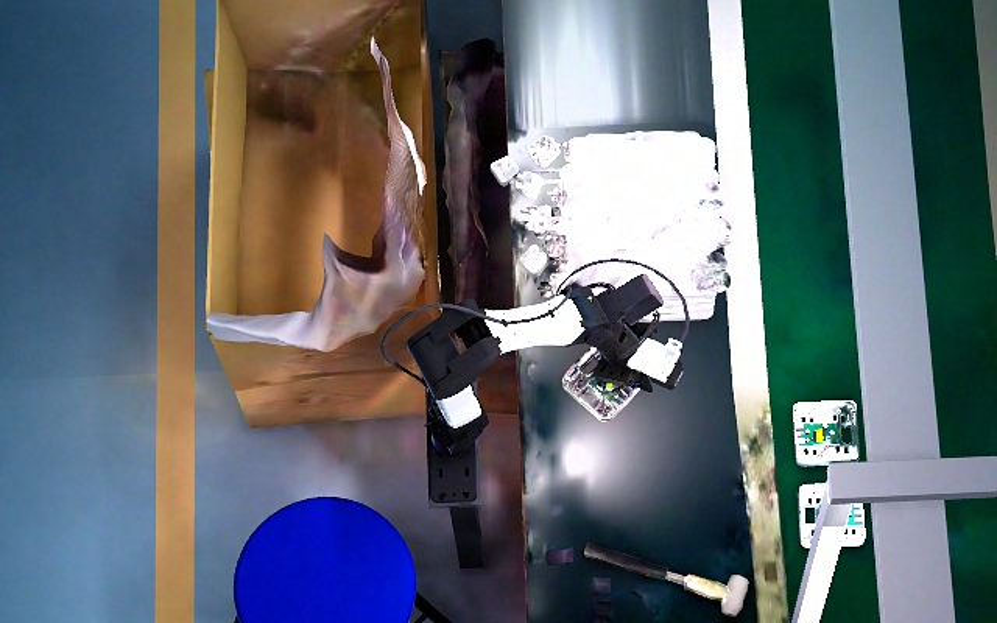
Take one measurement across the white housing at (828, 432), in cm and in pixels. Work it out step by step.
True size ≈ 10.1 cm
Edge pixels: (794, 434), (858, 431)
Size in pixels = √((858 - 794)² + (434 - 431)²) = 64 px
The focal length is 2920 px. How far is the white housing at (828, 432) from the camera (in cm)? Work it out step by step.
Distance from the camera = focal length × true size / size in pixels = 2920 × 10.1 / 64 = 460.8 cm
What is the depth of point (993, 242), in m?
4.608
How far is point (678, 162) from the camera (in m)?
4.587
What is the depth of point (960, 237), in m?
4.613
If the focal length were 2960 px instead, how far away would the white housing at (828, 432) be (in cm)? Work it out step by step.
Distance from the camera = focal length × true size / size in pixels = 2960 × 10.1 / 64 = 467.1 cm
